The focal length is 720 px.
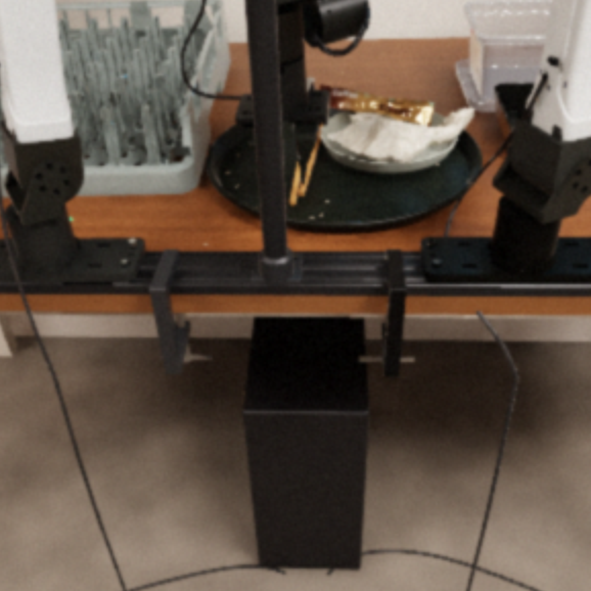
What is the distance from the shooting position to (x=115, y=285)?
30.01 inches

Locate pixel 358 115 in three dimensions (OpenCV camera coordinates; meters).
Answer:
(0.086, -0.248, 1.033)

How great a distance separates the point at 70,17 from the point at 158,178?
645 mm

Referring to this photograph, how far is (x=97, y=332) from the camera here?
1.86m

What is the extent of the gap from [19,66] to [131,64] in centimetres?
43.0

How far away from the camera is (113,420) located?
1625 millimetres

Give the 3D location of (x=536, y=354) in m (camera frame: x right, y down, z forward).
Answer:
(0.584, 0.149, 1.766)

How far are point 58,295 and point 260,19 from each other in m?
0.37

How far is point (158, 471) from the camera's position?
1.50 metres

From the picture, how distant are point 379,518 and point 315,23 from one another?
0.96 meters

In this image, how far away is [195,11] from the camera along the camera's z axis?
1287 millimetres

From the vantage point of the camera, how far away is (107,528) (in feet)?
4.55

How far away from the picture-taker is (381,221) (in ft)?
2.72

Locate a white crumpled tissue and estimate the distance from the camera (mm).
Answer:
(373,135), 966 mm

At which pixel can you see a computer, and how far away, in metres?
(322, 448), 1.101 metres

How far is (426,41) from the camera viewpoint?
1.37 metres
